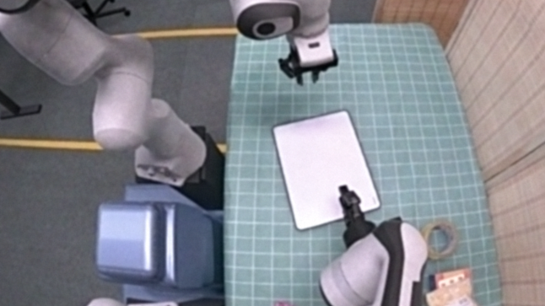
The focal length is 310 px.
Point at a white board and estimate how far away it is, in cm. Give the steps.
Position in the image: (315, 177)
Opposite edges: (283, 179), (365, 158)
Apparent size = sqrt((365 - 283)^2 + (179 - 158)^2) = 85 px
True size: about 22.6 cm
Depth = focal length * true size / apparent size = 310 * 22.6 / 85 = 82.4 cm
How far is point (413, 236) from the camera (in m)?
0.396
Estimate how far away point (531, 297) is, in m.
0.534
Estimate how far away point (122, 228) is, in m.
0.690
